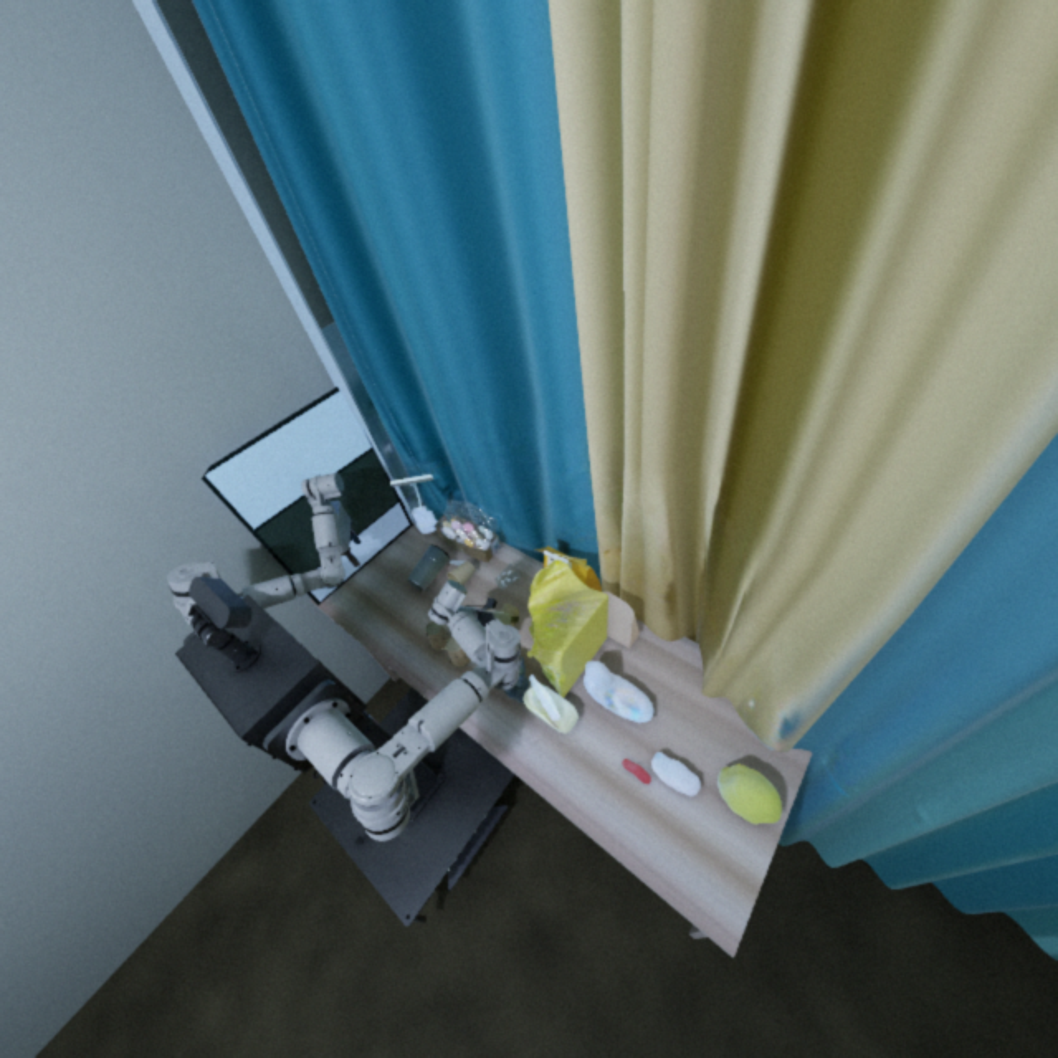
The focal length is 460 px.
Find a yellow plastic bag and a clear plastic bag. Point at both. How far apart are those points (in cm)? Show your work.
Yellow plastic bag: pixel (566, 605), depth: about 130.1 cm
Clear plastic bag: pixel (470, 526), depth: about 170.4 cm
Difference across the image: about 39.1 cm
Depth difference = 170.4 - 130.1 = 40.3 cm
Straight-line distance = sqrt(difference across the image^2 + depth difference^2) = sqrt(39.1^2 + 40.3^2) = 56.2 cm
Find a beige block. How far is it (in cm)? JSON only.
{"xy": [627, 633], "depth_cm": 137.5}
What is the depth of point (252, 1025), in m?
1.538
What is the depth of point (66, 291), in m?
0.972
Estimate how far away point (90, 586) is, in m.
1.196
